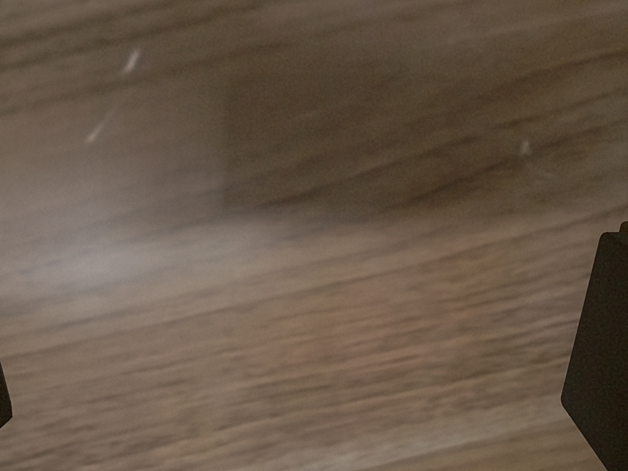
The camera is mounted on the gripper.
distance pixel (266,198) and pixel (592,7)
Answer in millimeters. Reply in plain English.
In the real scene, pixel (266,198) and pixel (592,7) are separated by 89 mm, point to point.

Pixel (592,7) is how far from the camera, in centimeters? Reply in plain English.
Relative to the camera, pixel (592,7) sits at a depth of 12.3 cm.

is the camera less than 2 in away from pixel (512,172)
no

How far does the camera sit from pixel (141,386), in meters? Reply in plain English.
The distance between the lens and pixel (141,386) is 0.132 m.

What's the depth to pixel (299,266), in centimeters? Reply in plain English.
Measured from the camera, pixel (299,266) is 13.0 cm away.

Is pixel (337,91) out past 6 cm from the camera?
yes

